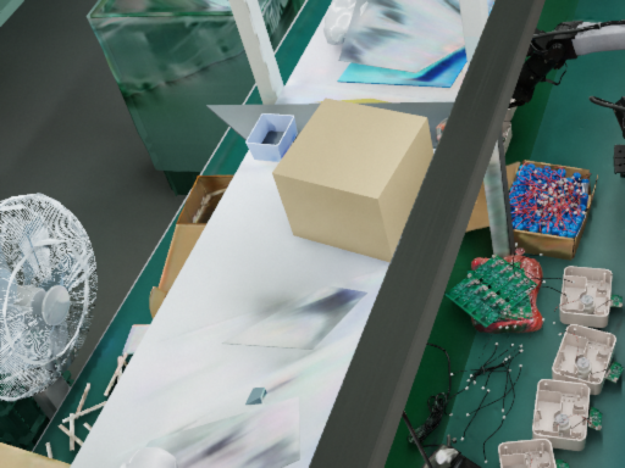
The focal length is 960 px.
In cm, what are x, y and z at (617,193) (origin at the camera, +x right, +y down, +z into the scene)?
(69.1, -9.3, 218.5)

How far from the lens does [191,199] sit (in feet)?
7.868

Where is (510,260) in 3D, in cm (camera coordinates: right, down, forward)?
(42.2, 5.6, 204.6)

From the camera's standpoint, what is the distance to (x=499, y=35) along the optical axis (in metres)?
0.972

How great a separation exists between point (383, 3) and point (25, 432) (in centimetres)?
145.5

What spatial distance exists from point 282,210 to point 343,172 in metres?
0.226

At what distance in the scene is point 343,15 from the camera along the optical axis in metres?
2.053

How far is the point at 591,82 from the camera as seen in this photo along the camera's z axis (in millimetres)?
2456

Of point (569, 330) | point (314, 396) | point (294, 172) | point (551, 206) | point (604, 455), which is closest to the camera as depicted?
point (314, 396)

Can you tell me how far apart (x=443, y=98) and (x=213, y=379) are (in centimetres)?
71.6

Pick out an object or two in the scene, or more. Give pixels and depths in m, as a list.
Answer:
- white plastic housing (575,308): 1.978 m
- fan (22,323): 1.966 m

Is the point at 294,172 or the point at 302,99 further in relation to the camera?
the point at 302,99

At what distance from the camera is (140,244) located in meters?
3.534

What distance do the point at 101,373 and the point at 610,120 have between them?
4.434 ft

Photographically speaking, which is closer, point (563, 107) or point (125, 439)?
point (125, 439)

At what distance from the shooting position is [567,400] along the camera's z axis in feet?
6.028

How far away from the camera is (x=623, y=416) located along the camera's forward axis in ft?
5.921

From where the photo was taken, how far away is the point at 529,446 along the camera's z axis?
69.50 inches
